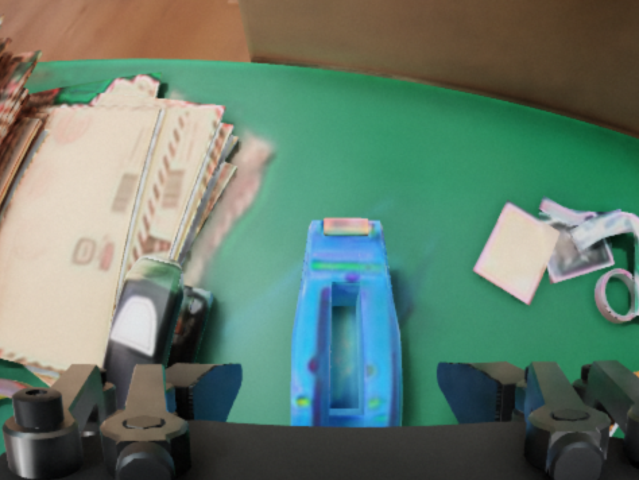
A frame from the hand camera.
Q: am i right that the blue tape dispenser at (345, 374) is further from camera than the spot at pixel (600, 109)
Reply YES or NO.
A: NO
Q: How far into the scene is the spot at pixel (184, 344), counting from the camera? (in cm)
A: 22cm, roughly.
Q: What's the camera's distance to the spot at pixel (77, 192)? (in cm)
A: The camera is 24cm from the spot at pixel (77, 192).
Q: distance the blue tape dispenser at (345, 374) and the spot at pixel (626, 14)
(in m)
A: They're about 0.27m apart.
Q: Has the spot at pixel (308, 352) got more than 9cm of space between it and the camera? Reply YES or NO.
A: YES
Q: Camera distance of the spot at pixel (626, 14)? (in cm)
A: Roughly 20cm.
